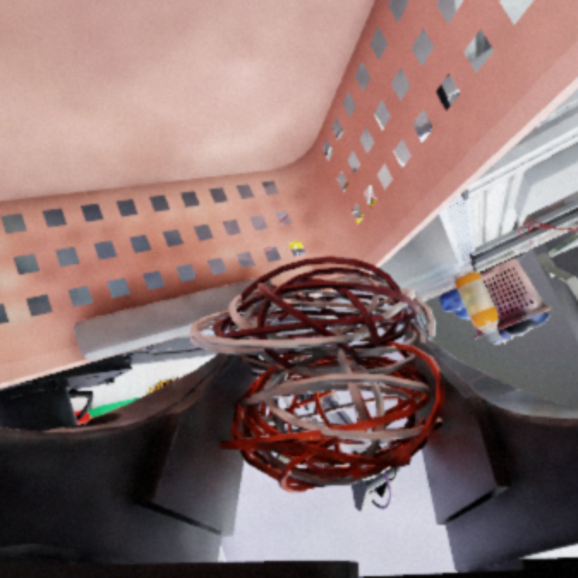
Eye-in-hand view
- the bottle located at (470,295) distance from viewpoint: 867mm
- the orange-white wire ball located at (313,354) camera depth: 110mm
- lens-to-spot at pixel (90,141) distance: 178mm
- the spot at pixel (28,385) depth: 386mm
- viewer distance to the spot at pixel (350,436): 85mm
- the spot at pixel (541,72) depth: 105mm
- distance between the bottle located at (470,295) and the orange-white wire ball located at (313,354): 886mm
